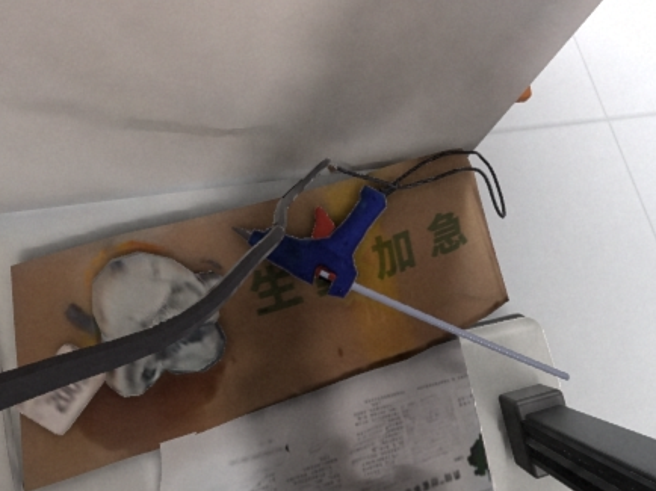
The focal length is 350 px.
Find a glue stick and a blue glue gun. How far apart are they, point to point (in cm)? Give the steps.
Glue stick: pixel (493, 348), depth ≈ 34.0 cm
Blue glue gun: pixel (319, 247), depth ≈ 32.4 cm
Difference across the image ≈ 19.5 cm
Depth difference = 34.0 - 32.4 = 1.6 cm
Total distance = √(difference across the image² + depth difference²) = √(19.5² + 1.6²) = 19.6 cm
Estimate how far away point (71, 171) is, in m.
0.286
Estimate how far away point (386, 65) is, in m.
0.232
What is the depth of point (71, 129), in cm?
23.4
